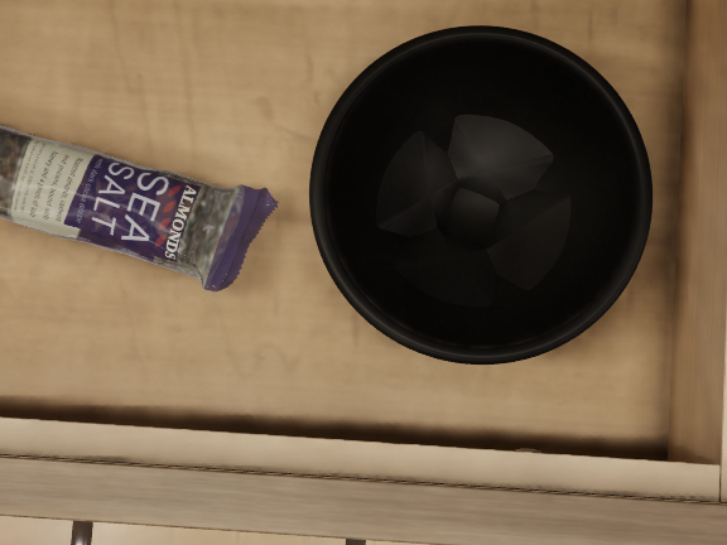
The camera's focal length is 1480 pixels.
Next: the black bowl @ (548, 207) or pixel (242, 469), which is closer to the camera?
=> I'd say pixel (242, 469).
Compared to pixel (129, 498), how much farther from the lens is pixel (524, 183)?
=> Depth difference is 105 mm.
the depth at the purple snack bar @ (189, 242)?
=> I'd estimate 573 mm.
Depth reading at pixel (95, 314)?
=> Looks like 588 mm.
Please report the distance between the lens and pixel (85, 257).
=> Around 591 mm.
